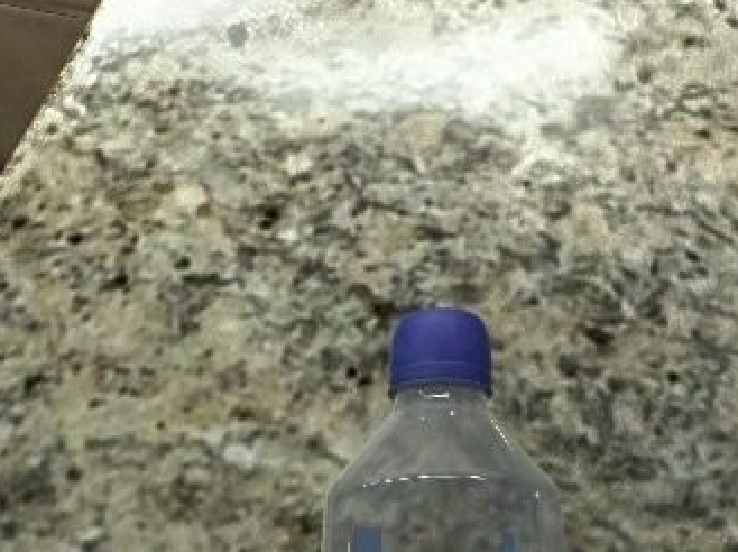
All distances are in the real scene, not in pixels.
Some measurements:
Q1. What's the distance between pixel 588,351 and pixel 447,328?
A1. They're about 0.066 m apart.

Q2. What's the 3D distance pixel 194,268 to pixel 382,245?
A2. 0.070 m

Q3. What distance separates pixel 447,328 from the camera?
A3. 0.182 m, roughly.

Q4. How far is pixel 588,351 from where the picture was taken?
A4. Pixel 588,351 sits about 0.218 m away.

Q5. how far between pixel 191,90 and pixel 229,111
A5. 0.020 m or so.

Q6. What's the extra depth of pixel 229,111 beyond pixel 568,339?
A6. Approximately 0.059 m.

Q7. Does the camera see pixel 382,245 at a greater distance than pixel 191,90? (yes/no)
A7. no

